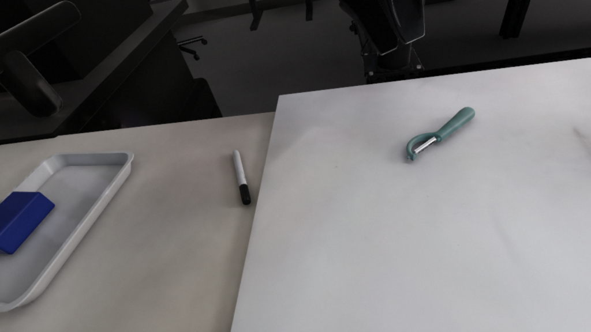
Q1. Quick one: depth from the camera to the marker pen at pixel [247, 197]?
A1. 502 millimeters.

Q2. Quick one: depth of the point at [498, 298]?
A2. 331 millimeters.

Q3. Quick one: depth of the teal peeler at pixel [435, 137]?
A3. 507 millimeters.

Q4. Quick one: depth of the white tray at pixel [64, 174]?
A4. 666 millimeters.

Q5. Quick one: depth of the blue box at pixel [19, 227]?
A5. 532 millimeters.

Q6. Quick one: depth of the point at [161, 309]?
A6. 407 millimeters.

